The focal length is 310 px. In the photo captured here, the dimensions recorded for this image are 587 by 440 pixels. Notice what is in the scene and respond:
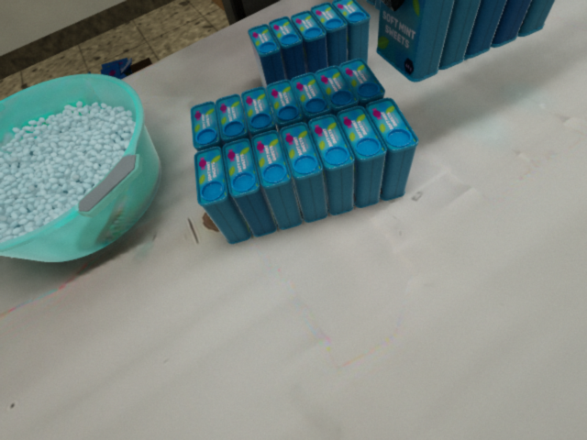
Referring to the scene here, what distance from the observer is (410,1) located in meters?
0.30

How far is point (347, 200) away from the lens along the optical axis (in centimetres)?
40.3

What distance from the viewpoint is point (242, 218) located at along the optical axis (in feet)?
1.31

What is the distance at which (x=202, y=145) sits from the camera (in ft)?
1.30

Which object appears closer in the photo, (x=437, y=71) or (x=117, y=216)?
(x=437, y=71)

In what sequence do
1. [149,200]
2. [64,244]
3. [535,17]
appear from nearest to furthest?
[535,17]
[64,244]
[149,200]

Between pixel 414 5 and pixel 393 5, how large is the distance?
0.063ft

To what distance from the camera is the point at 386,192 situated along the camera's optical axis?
0.41 meters

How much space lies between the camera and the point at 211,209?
355 millimetres

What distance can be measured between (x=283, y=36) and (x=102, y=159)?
33.7cm

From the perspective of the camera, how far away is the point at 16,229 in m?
0.43

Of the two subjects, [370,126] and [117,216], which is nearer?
[370,126]

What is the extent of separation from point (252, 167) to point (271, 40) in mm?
256

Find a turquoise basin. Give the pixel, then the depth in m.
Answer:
[92,234], 0.412 m

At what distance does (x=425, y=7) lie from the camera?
0.29m

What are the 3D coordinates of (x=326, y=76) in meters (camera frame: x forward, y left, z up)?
(0.427, -0.044, 0.196)

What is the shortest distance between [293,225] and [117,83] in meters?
0.34

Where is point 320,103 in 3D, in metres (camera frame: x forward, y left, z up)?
(0.406, -0.035, 0.152)
